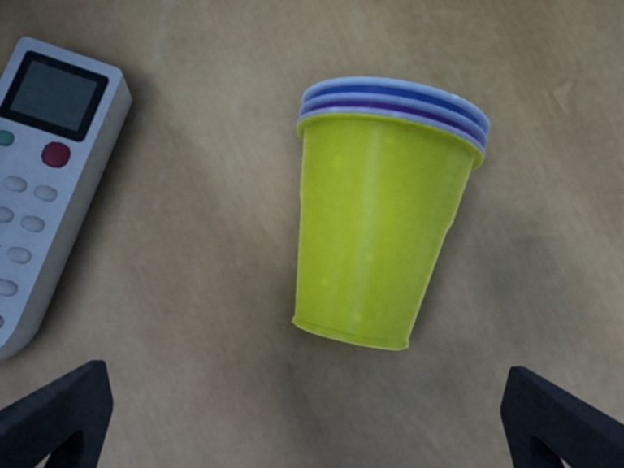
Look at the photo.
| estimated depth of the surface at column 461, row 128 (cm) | 17.4 |
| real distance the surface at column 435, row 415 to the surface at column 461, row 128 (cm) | 12.5 |
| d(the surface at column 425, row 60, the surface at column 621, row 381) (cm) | 18.1 |
